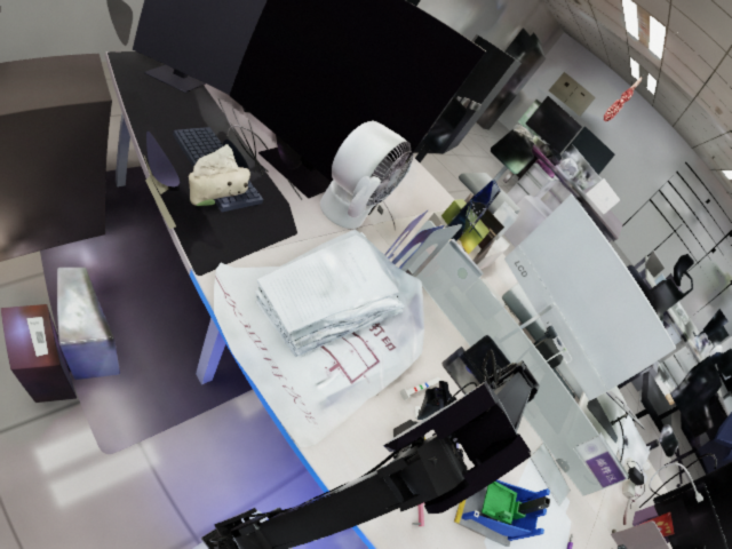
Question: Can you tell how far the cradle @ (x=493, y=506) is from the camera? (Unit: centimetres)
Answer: Maybe 65.0 centimeters.

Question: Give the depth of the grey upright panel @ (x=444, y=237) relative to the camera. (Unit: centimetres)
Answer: 93.6 centimeters, roughly.

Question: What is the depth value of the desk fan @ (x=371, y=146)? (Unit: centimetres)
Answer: Estimated at 89.5 centimeters.

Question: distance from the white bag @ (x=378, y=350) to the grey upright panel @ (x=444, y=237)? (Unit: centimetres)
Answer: Somewhere around 34.1 centimeters.

